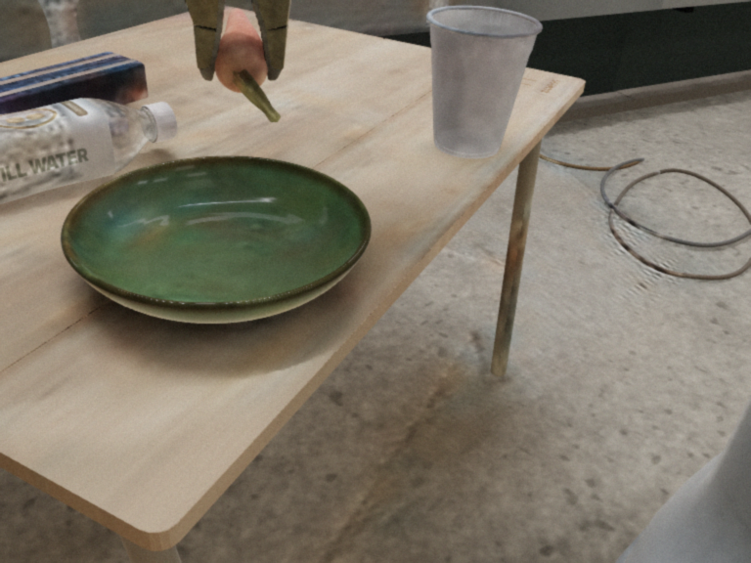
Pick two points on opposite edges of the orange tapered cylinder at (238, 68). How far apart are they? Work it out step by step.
Actual size ≈ 3.9 cm
Opposite edges: (216, 75), (265, 62)
Apparent size = √((265 - 216)² + (75 - 62)²) = 51 px
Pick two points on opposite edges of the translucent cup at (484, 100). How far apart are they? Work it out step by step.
Actual size ≈ 14.4 cm
Opposite edges: (484, 7), (484, 158)
Apparent size = 158 - 7 = 151 px
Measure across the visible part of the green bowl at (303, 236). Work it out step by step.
Actual size ≈ 19.4 cm
Opposite edges: (60, 239), (369, 239)
Apparent size = 369 - 60 = 309 px
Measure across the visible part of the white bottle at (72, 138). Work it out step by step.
Actual size ≈ 6.6 cm
Opposite edges: (65, 101), (81, 181)
Apparent size = √((81 - 65)² + (181 - 101)²) = 82 px
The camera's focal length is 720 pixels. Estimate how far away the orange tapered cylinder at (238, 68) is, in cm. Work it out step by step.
Distance from the camera = focal length · actual size / apparent size = 720 · 3.9 / 51 = 55.1 cm
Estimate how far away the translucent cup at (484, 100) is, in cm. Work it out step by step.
Distance from the camera = focal length · actual size / apparent size = 720 · 14.4 / 151 = 68.7 cm
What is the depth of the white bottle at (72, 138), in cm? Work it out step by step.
Distance from the camera = focal length · actual size / apparent size = 720 · 6.6 / 82 = 58.0 cm
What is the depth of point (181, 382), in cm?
40.0
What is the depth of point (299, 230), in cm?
52.7
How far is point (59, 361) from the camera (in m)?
0.408
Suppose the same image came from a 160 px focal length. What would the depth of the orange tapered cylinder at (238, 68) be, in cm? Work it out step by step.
Distance from the camera = focal length · actual size / apparent size = 160 · 3.9 / 51 = 12.2 cm
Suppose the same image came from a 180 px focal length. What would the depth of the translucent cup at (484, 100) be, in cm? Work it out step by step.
Distance from the camera = focal length · actual size / apparent size = 180 · 14.4 / 151 = 17.2 cm
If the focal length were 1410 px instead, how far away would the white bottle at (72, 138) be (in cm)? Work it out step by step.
Distance from the camera = focal length · actual size / apparent size = 1410 · 6.6 / 82 = 113.5 cm
